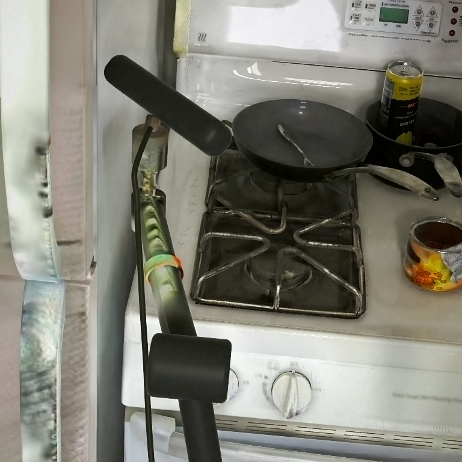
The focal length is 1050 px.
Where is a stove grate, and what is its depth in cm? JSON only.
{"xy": [283, 213], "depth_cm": 143.0}
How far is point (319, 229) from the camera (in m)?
1.485
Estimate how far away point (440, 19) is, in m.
1.600
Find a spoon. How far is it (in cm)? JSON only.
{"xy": [284, 132], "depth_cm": 159.6}
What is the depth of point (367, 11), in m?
1.601
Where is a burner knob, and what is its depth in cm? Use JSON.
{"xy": [293, 382], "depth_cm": 125.6}
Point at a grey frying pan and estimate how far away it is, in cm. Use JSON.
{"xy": [335, 158], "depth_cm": 155.8}
